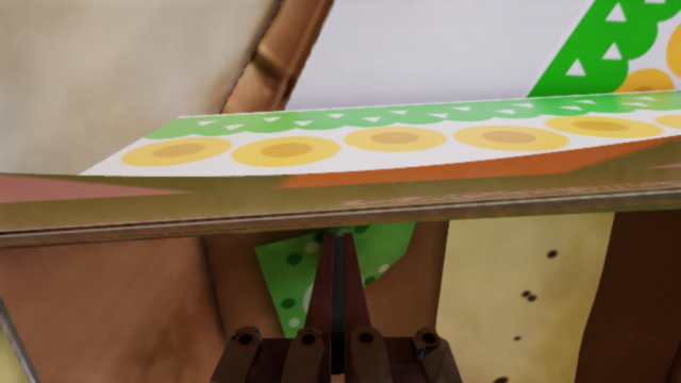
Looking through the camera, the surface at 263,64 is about 22 centimeters away.
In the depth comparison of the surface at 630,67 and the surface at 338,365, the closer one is the surface at 338,365.
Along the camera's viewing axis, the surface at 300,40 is 22 centimeters out.
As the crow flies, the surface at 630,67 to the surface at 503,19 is 7 centimeters.
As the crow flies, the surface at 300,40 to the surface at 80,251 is 17 centimeters.
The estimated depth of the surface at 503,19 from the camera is 18 centimeters.
